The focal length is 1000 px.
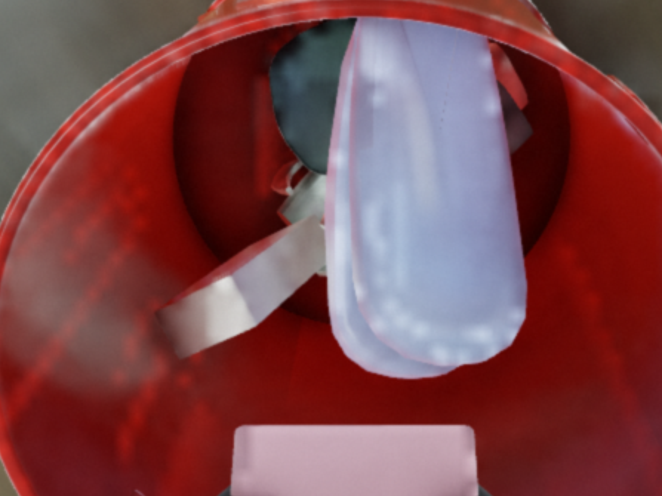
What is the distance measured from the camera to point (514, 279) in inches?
5.95

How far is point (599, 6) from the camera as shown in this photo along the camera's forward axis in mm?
227

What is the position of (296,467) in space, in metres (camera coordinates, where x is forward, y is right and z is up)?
(0.085, -0.003, -0.019)

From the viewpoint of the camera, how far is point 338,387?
22.2cm

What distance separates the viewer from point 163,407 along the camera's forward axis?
18.0 centimetres

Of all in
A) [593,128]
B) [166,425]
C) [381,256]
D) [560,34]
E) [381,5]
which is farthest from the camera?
[560,34]

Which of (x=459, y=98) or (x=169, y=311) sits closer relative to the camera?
(x=459, y=98)

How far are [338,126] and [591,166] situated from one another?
0.201 feet

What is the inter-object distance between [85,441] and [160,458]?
20 mm

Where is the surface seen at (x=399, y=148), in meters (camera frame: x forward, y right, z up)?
(0.155, 0.011, 0.015)

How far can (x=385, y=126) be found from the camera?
0.156 m

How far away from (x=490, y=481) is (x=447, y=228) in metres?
0.052

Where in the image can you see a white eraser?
(206, 310)

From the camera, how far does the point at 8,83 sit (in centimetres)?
23.7

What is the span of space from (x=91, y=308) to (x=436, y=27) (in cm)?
7.4

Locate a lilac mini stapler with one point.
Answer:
(446, 287)

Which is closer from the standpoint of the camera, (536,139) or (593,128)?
(593,128)

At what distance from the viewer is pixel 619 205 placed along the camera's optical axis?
183mm

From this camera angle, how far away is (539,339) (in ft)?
0.679
